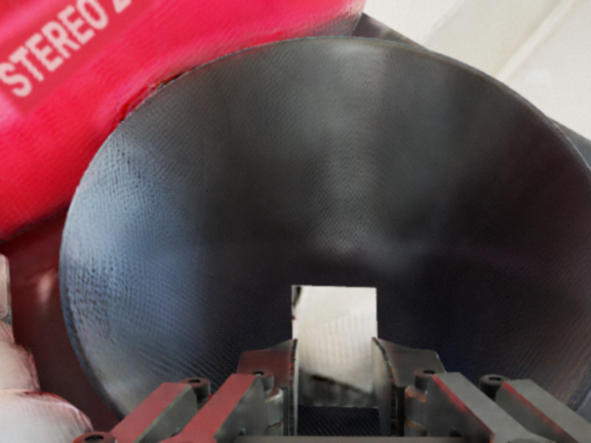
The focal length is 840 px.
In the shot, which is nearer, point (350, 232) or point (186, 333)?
point (186, 333)

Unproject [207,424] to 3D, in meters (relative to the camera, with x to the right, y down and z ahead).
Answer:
(-0.014, 0.033, 0.139)

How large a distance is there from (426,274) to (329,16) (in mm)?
107

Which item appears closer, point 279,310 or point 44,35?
point 44,35

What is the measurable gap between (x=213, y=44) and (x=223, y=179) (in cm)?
4.6

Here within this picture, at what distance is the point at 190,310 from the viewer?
27.8 cm

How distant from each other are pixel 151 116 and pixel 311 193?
0.069 m

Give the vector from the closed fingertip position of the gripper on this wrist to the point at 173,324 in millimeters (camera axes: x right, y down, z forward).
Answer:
(-50, -4, 29)

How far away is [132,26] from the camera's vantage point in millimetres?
260

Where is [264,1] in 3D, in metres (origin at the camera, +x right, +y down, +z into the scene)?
(-0.010, -0.074, 0.284)

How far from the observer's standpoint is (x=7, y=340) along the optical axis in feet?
0.850

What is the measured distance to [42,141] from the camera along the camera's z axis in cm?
27.4

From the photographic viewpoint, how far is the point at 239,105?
27.6 centimetres

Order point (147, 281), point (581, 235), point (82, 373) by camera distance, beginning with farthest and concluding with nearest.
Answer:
point (82, 373)
point (147, 281)
point (581, 235)

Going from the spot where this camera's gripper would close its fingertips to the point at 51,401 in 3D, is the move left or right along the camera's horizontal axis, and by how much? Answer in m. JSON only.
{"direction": "left", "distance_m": 0.079}

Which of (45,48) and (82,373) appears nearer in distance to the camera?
(45,48)

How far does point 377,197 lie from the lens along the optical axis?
0.980ft

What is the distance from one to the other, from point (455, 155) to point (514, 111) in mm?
28

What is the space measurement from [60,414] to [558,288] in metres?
0.146

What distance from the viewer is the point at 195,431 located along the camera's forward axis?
0.136 metres

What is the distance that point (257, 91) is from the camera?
0.904 feet

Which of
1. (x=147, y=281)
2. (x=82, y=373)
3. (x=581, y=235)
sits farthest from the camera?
(x=82, y=373)

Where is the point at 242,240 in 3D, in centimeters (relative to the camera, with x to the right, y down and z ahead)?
(-1.8, 0.7, 29.6)

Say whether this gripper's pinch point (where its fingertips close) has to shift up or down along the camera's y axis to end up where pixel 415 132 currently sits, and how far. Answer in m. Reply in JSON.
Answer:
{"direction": "up", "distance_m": 0.066}

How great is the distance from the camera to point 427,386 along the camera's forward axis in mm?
164

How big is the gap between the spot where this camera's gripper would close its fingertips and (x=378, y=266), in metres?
0.067

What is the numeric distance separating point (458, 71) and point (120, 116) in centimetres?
11.3
